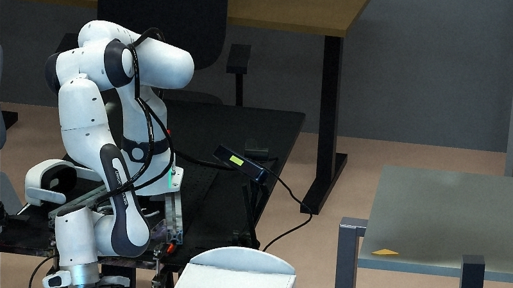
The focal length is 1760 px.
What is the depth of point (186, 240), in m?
4.400
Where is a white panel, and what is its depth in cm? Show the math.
Location: (251, 263)
Edge pixels: (200, 253), (289, 263)
Apparent size = √((289 − 200)² + (263 − 253)²) = 90 px
True size ≈ 20.9 cm
Depth = focal length × true size / apparent size = 1760 × 20.9 / 90 = 408.7 cm
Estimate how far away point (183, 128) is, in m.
5.167
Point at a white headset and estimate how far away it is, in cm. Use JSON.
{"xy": [49, 184], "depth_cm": 450.9}
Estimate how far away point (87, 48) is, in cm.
409.0
